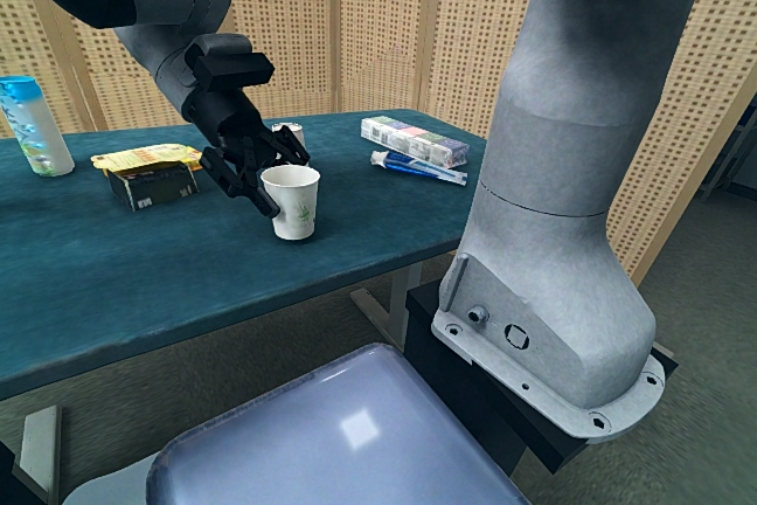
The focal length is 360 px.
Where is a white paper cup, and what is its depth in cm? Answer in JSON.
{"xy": [301, 205], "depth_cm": 44.9}
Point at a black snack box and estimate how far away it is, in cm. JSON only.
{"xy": [178, 180], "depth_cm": 55.9}
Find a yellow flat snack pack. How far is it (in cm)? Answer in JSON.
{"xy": [166, 156], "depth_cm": 55.2}
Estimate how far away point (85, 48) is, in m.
1.058
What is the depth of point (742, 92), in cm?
92.0
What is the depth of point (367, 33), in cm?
147.5
